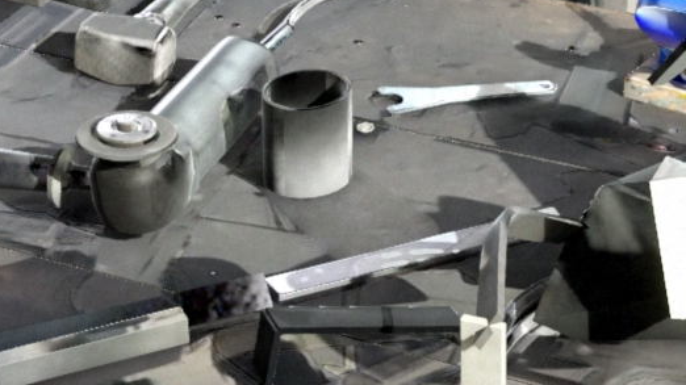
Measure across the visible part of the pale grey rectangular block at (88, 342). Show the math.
Actual size ~ 2.4 cm
Opposite edges: (85, 329), (94, 366)
Size in the image = sqrt((94 - 85)**2 + (366 - 329)**2) = 38 px
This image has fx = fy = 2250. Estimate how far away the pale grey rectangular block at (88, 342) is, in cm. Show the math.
Distance = focal length * actual size / size in the image = 2250 * 2.4 / 38 = 142.1 cm
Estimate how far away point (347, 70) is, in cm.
181.6
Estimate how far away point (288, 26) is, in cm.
183.7
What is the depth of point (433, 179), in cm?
165.8
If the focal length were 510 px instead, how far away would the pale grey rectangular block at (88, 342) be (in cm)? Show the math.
Distance = focal length * actual size / size in the image = 510 * 2.4 / 38 = 32.2 cm
